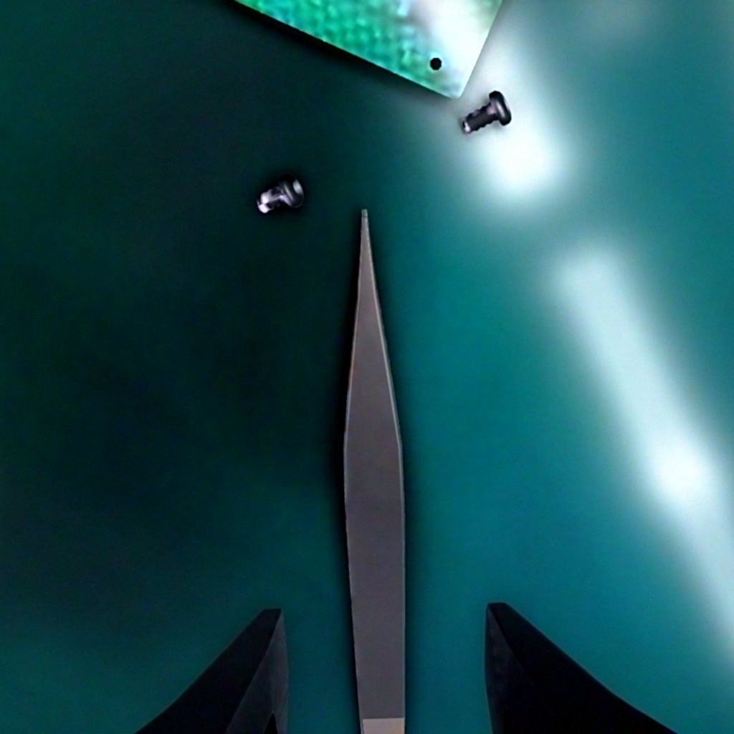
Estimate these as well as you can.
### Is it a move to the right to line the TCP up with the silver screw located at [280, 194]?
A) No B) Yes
A)

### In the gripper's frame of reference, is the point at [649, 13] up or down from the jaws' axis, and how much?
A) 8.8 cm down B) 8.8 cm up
B)

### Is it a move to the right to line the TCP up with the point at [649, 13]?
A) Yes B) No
A)

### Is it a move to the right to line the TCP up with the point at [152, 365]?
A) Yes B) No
B)

